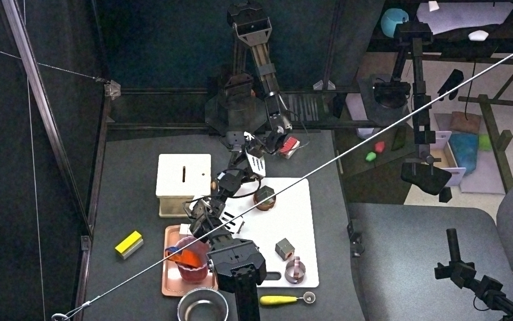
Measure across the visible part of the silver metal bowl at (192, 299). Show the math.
Physical size ≈ 12.3 cm
Edge pixels: (178, 304), (227, 304)
Size in the image = 227 − 178 = 49 px
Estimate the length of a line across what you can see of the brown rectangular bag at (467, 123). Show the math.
Physical size ≈ 14.7 cm
Edge pixels: (450, 120), (479, 125)
Size in the image = √((479 − 450)² + (125 − 120)²) = 29 px
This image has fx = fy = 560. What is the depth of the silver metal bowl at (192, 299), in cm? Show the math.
Depth = focal length × physical size / size in the image = 560 × 12.3 / 49 = 140.6 cm
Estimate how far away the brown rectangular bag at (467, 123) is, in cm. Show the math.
Depth = focal length × physical size / size in the image = 560 × 14.7 / 29 = 283.9 cm
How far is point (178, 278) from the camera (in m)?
1.51
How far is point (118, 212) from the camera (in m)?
1.64
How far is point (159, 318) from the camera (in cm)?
143.9
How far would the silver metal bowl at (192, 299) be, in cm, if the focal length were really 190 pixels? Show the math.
Depth = focal length × physical size / size in the image = 190 × 12.3 / 49 = 47.7 cm
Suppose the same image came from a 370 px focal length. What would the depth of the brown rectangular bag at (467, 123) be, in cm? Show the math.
Depth = focal length × physical size / size in the image = 370 × 14.7 / 29 = 187.6 cm
